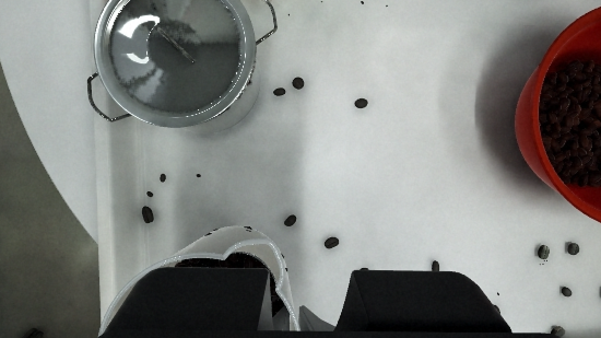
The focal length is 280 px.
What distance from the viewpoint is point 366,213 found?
0.816 feet

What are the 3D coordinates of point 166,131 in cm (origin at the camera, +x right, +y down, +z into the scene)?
(-11.4, -3.2, 24.1)

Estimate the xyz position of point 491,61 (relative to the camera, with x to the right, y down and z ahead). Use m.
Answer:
(0.170, -0.096, 0.253)

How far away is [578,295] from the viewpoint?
10.13 inches

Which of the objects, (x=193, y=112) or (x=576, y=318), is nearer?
(x=193, y=112)

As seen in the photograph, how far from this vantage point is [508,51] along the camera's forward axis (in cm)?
25.4

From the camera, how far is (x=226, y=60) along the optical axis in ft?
0.579

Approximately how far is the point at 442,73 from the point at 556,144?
108mm

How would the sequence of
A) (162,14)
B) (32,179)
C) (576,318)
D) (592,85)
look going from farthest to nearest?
(32,179) > (576,318) > (592,85) > (162,14)

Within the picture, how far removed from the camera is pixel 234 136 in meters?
0.243

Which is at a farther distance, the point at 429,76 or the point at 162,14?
the point at 429,76

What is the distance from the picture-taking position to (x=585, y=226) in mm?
257

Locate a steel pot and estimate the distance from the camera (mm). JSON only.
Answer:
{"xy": [251, 91], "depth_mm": 209}

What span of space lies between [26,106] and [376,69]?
0.303 m

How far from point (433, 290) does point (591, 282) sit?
0.334m

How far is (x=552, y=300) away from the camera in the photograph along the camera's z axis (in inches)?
10.09

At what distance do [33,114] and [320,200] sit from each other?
0.257m

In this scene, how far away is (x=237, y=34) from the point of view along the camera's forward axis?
177 mm
